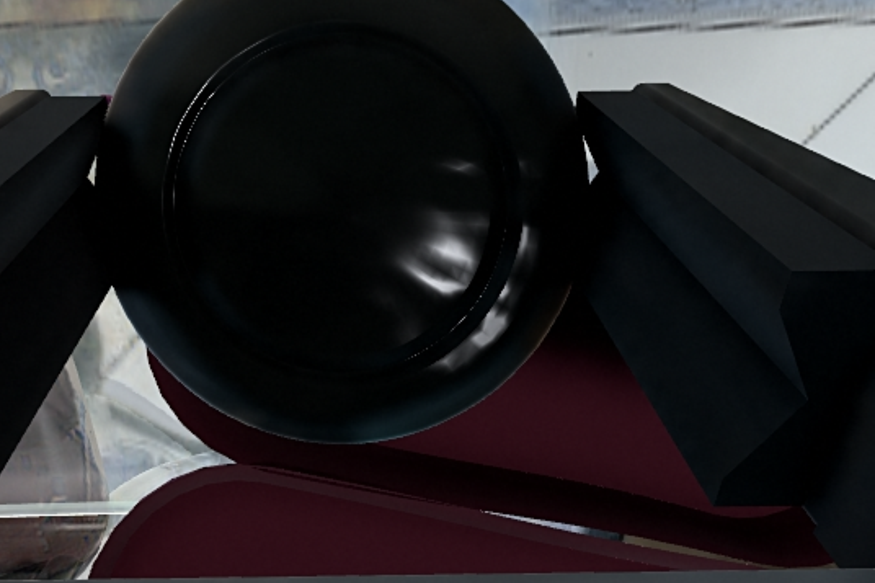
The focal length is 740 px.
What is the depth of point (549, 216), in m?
0.088
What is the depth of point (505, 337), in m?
0.091
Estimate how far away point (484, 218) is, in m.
0.087
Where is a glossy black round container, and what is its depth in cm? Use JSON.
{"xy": [322, 268], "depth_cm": 8.8}
